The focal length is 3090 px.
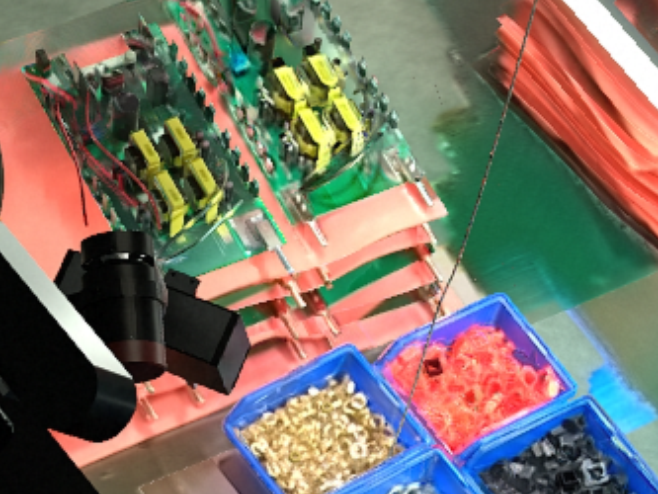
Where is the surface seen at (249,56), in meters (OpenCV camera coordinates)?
(-0.068, -0.165, 2.678)

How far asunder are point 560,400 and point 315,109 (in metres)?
0.329

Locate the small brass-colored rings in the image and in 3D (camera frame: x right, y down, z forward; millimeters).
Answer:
(332, 435), at (3, 158, 2585)

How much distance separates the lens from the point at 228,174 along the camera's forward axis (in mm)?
2563

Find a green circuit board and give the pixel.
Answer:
[123,115]

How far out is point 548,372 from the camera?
261.6 cm

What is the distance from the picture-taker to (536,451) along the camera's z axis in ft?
8.457

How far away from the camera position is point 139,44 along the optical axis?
2.682 m

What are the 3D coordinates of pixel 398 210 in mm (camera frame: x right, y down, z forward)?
(58, -31, 2615)

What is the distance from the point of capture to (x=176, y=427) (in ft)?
8.534

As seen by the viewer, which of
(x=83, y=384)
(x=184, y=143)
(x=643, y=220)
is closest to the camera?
(x=83, y=384)

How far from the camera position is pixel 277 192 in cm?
261.2

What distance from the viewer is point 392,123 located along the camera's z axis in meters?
2.648

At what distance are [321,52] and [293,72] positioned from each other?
6.0cm

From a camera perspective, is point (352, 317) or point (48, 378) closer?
point (48, 378)

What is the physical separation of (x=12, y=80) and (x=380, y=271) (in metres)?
0.357

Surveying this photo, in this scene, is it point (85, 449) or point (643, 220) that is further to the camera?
point (643, 220)

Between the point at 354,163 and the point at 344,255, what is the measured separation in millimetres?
79

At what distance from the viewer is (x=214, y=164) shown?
2613 millimetres
